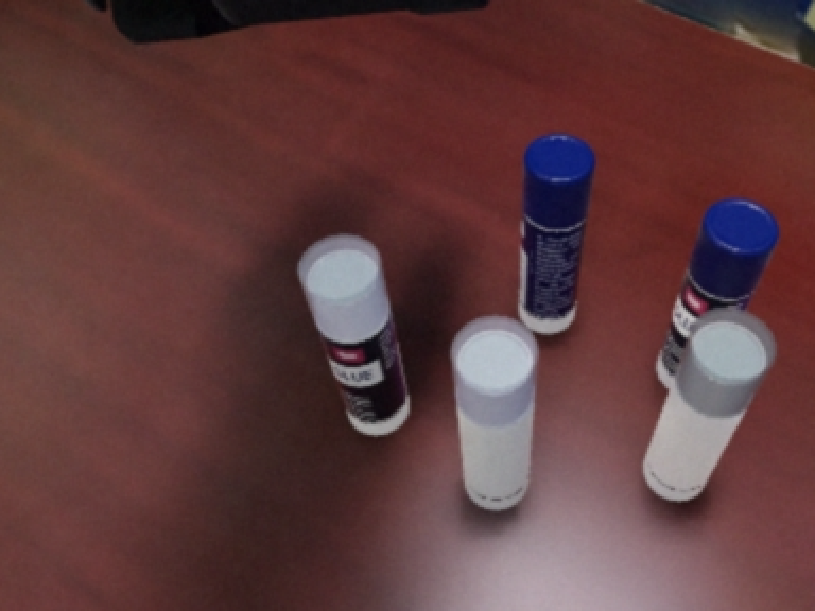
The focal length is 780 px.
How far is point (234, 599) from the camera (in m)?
0.27
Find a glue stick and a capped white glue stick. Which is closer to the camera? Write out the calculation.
Glue stick: pixel (383, 395), depth ≈ 28.5 cm
Capped white glue stick: pixel (684, 433), depth ≈ 25.4 cm
Depths: 25.4 < 28.5
Answer: capped white glue stick
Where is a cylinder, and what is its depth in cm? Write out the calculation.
Position in the image: (493, 357)
Opposite edges: (495, 316), (495, 428)
Apparent size = 428 - 316 = 112 px
Physical size ≈ 3.4 cm
Depth = focal length × physical size / apparent size = 780 × 3.4 / 112 = 23.7 cm
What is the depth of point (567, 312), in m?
0.33
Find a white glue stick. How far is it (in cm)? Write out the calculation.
Position in the image: (497, 461)
Opposite edges: (462, 457), (530, 455)
Apparent size = √((530 - 462)² + (457 - 455)²) = 68 px
Physical size ≈ 2.3 cm
Depth = focal length × physical size / apparent size = 780 × 2.3 / 68 = 26.4 cm
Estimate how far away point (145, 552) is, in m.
0.28
